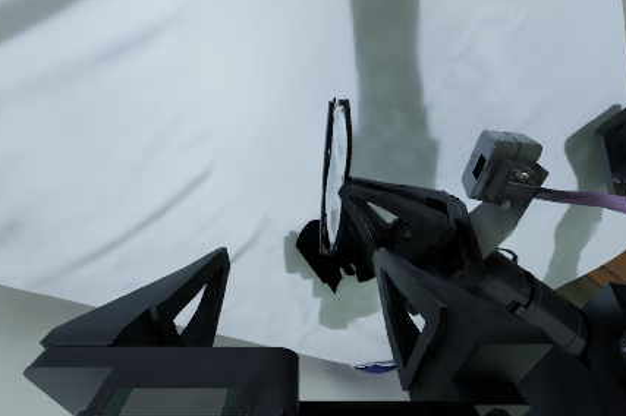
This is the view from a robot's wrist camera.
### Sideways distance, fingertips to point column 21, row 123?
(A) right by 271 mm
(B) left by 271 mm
B

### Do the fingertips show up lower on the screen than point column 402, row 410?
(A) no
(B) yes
A

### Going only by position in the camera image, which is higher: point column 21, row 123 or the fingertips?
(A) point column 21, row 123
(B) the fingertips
A

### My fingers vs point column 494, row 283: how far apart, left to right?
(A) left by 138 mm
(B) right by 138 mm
B

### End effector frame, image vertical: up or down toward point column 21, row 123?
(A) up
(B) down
A

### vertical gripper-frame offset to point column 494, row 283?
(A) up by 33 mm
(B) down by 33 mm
B

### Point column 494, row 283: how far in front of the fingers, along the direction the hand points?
6 mm.

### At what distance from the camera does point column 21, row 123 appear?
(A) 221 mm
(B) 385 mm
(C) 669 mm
A

